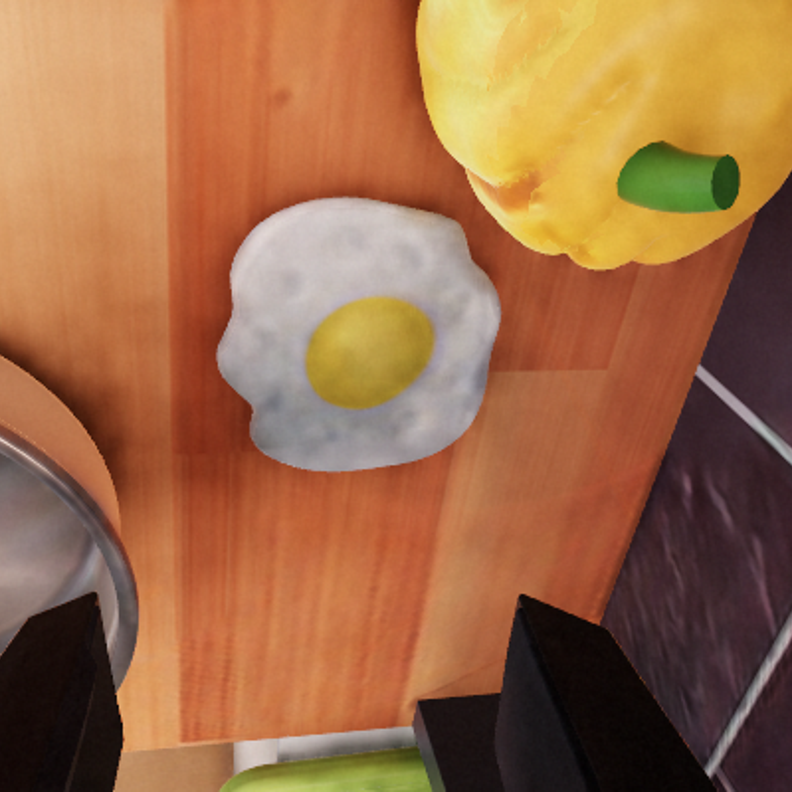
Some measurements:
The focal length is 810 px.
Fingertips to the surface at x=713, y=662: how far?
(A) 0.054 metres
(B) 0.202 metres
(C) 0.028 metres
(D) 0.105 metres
D
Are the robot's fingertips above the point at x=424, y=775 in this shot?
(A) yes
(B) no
A
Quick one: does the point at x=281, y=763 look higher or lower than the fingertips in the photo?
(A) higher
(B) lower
B
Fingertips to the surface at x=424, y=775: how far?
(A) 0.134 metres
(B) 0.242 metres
A
